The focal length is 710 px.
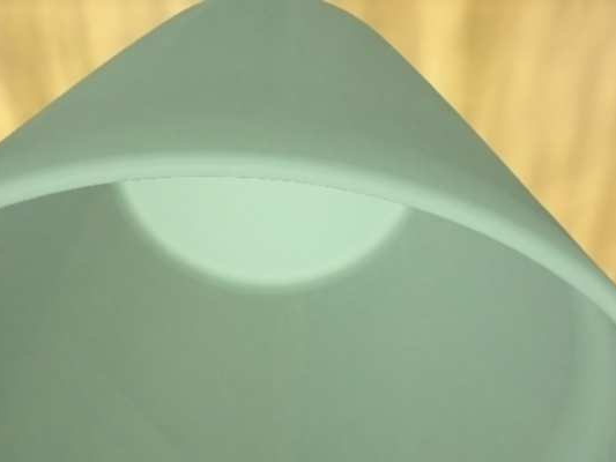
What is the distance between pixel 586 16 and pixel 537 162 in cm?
2.9

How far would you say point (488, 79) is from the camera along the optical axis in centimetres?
13.4

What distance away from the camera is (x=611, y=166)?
144mm

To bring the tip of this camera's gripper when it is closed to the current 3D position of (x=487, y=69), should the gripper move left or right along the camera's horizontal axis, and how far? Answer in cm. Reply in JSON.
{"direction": "right", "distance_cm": 4.0}

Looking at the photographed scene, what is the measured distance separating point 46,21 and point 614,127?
0.108 metres

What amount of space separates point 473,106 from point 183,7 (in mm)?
57

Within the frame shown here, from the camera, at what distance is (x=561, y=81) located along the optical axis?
134 millimetres

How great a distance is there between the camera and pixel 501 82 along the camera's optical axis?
134mm

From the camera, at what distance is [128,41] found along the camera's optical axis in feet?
0.423

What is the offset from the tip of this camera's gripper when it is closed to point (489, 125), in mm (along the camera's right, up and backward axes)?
(42, 34, -52)

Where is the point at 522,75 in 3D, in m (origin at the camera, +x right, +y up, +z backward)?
(0.040, 0.029, -0.134)

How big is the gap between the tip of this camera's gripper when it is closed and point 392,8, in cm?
7.0

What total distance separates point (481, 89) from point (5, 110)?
9.1 cm

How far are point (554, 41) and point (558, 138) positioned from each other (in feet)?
0.064

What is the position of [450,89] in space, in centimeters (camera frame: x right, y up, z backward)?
(2.7, 2.7, -13.5)

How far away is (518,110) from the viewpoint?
0.137m

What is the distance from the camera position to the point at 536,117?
5.43 inches

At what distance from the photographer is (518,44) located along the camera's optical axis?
0.428 feet

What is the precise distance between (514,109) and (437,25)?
0.023 meters

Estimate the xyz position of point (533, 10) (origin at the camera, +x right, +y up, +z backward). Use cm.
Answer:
(4.0, 3.9, -12.8)

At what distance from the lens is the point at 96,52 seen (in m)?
0.130
